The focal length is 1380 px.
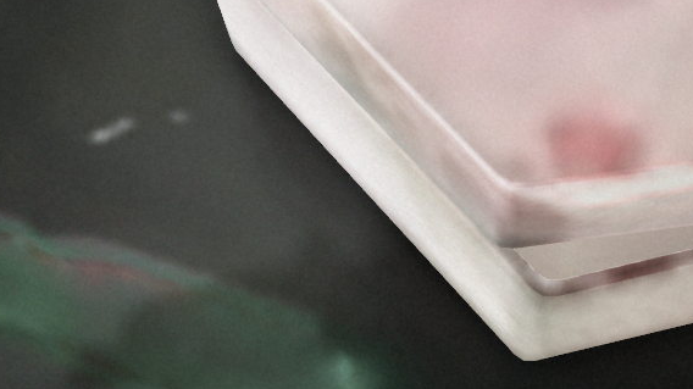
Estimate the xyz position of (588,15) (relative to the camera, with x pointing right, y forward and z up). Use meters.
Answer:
(0.029, 0.166, 0.022)

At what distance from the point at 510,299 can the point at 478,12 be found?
0.050 meters

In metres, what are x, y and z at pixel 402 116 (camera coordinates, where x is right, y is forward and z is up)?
(0.007, 0.178, 0.010)

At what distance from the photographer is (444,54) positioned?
0.166 m

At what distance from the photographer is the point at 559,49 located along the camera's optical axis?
16.5cm

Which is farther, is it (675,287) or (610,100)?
(675,287)

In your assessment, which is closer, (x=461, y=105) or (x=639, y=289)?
(x=461, y=105)

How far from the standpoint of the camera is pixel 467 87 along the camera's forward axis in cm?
16.5

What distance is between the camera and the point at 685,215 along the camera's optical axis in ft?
0.590

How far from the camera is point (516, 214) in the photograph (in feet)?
0.560

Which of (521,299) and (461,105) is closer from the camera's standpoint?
(461,105)

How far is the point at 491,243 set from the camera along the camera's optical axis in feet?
0.612

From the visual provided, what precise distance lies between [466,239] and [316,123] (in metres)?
0.045

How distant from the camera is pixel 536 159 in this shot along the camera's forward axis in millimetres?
161

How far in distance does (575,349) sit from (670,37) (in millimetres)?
74

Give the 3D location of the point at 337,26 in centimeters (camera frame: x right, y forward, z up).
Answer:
(-0.1, 17.3, 2.1)

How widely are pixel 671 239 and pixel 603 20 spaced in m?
0.072

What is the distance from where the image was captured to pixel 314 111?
0.739 ft

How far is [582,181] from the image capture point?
0.161 metres

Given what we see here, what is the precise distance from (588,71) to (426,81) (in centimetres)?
1.9
